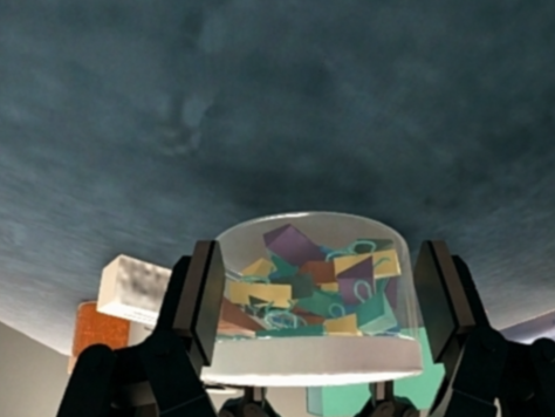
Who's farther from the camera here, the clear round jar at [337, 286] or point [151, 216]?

point [151, 216]

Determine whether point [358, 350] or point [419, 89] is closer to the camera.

point [419, 89]

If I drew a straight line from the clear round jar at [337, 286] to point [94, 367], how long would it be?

around 8.5 centimeters

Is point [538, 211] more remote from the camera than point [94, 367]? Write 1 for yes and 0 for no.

1

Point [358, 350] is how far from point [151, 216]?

around 10.1 centimeters

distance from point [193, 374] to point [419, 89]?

around 9.3 centimeters

